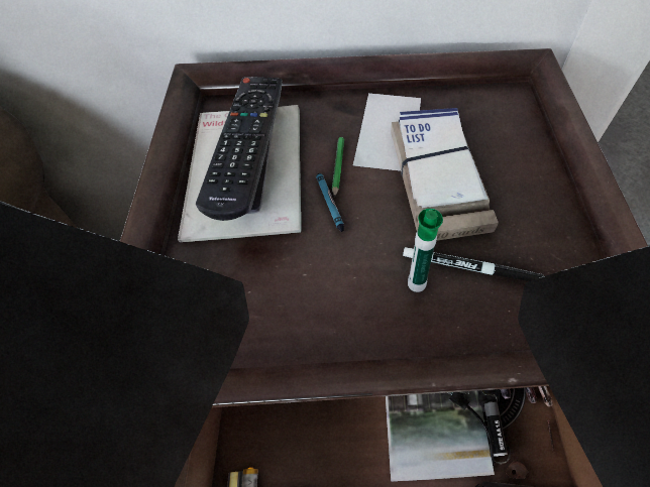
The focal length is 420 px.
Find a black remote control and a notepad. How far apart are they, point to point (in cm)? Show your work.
Black remote control: at (249, 133), depth ~ 44.4 cm
Notepad: at (439, 136), depth ~ 48.0 cm
Offset across the image ~ 20.8 cm
Depth offset = 48.0 - 44.4 = 3.6 cm
Total distance = sqrt(offset across the image**2 + depth offset**2) = sqrt(20.8**2 + 3.6**2) = 21.1 cm
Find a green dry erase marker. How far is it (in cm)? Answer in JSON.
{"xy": [414, 284], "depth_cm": 39.0}
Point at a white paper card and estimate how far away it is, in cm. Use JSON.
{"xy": [371, 151], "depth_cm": 49.8}
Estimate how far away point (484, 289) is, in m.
0.402
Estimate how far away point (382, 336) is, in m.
0.377
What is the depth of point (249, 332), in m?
0.379
